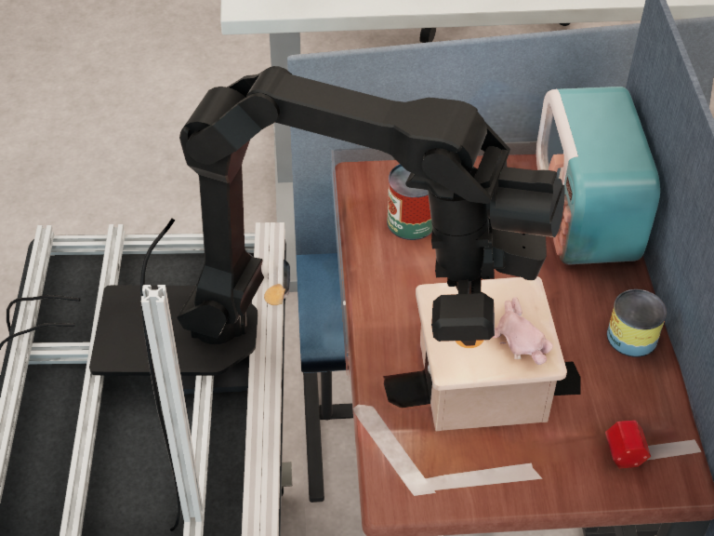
Measured from the camera, the red hexagonal block at <634, 443> is 4.4 feet away.
Of the two, the spot at <315, 20> and the pink toy at <516, 324>, the farther is the spot at <315, 20>.
From the lens, the spot at <150, 198> is about 8.6 feet away.
The distance separating the red hexagonal block at <634, 443> and the spot at <150, 198> is roughly 5.0 feet.
Of the pair the spot at <599, 524> and the spot at <176, 397>, the one farther out is the spot at <599, 524>.
